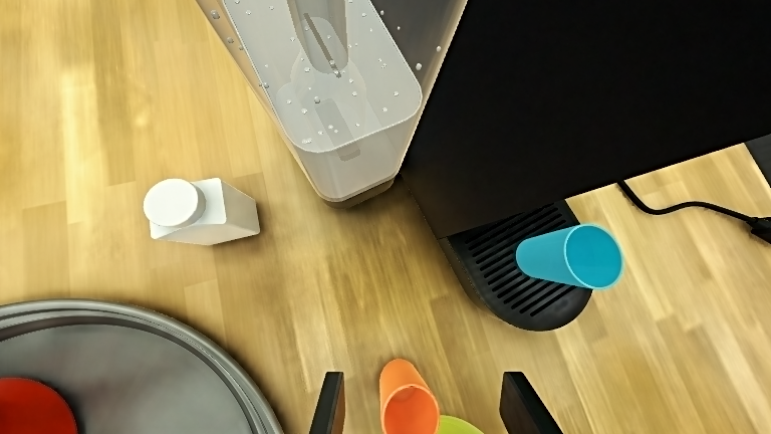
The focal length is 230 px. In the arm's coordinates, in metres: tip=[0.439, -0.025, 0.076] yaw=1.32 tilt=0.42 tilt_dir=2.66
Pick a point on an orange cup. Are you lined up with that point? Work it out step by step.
Orange cup: pixel (422, 413)
Where the gripper would land: (390, 319)
Gap right in the image: about 0.020 m
Gap up in the image: about -0.058 m
Image right, in the arm's axes = (cos(yaw), sin(yaw)) = (cos(1.32), sin(1.32)) = (0.248, 0.969)
Image up, in the arm's axes = (-sin(yaw), cos(yaw)) = (-0.969, 0.248)
Move = gap right * image right + gap up * image up = 0.020 * (0.248, 0.969) + (-0.058) * (-0.969, 0.248) = (0.061, 0.005) m
New position = tip + move = (0.439, -0.025) + (0.061, 0.005) = (0.500, -0.020) m
Length of the move = sqrt(0.061^2 + 0.005^2) = 0.061 m
Lined up (within 0.02 m)? 0.061 >= 0.02, so no
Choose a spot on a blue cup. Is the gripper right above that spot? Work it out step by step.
Blue cup: pixel (557, 249)
Where the gripper would land: (390, 319)
Gap right in the image: about 0.101 m
Gap up in the image: about 0.057 m
Image right, in the arm's axes = (cos(yaw), sin(yaw)) = (cos(1.32), sin(1.32)) = (0.248, 0.969)
Image up, in the arm's axes = (-sin(yaw), cos(yaw)) = (-0.969, 0.248)
Move = gap right * image right + gap up * image up = 0.101 * (0.248, 0.969) + 0.057 * (-0.969, 0.248) = (-0.030, 0.112) m
New position = tip + move = (0.439, -0.025) + (-0.030, 0.112) = (0.409, 0.087) m
Length of the move = sqrt((-0.030)^2 + 0.112^2) = 0.116 m
Lined up (within 0.02 m)? 0.116 >= 0.02, so no
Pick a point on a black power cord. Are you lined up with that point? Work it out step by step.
Black power cord: pixel (763, 228)
Where the gripper would land: (390, 319)
Gap right in the image: about 0.414 m
Gap up in the image: about 0.086 m
Image right, in the arm's axes = (cos(yaw), sin(yaw)) = (cos(1.32), sin(1.32)) = (0.248, 0.969)
Image up, in the arm's axes = (-sin(yaw), cos(yaw)) = (-0.969, 0.248)
Move = gap right * image right + gap up * image up = 0.414 * (0.248, 0.969) + 0.086 * (-0.969, 0.248) = (0.019, 0.422) m
New position = tip + move = (0.439, -0.025) + (0.019, 0.422) = (0.458, 0.397) m
Length of the move = sqrt(0.019^2 + 0.422^2) = 0.422 m
Lined up (within 0.02 m)? 0.422 >= 0.02, so no
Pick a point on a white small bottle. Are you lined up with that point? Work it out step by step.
White small bottle: pixel (222, 226)
Where the gripper would land: (390, 319)
Gap right in the image: about -0.123 m
Gap up in the image: about 0.074 m
Image right, in the arm's axes = (cos(yaw), sin(yaw)) = (cos(1.32), sin(1.32)) = (0.248, 0.969)
Image up, in the arm's axes = (-sin(yaw), cos(yaw)) = (-0.969, 0.248)
Move = gap right * image right + gap up * image up = -0.123 * (0.248, 0.969) + 0.074 * (-0.969, 0.248) = (-0.102, -0.101) m
New position = tip + move = (0.439, -0.025) + (-0.102, -0.101) = (0.337, -0.126) m
Length of the move = sqrt((-0.102)^2 + (-0.101)^2) = 0.144 m
Lined up (within 0.02 m)? 0.144 >= 0.02, so no
